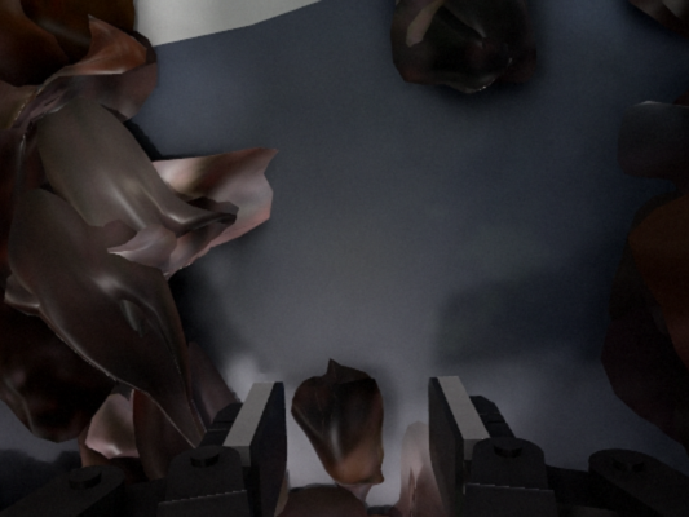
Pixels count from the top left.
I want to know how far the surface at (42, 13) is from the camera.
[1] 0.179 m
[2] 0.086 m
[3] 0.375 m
[1]

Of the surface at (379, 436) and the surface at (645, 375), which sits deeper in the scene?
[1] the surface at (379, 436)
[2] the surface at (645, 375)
[1]

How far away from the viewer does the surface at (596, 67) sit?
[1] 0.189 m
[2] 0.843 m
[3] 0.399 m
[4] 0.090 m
[1]

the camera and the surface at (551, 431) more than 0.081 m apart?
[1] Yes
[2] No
[1]

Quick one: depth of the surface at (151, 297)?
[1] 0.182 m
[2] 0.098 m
[1]

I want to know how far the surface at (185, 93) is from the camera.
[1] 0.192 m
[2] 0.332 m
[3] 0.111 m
[1]

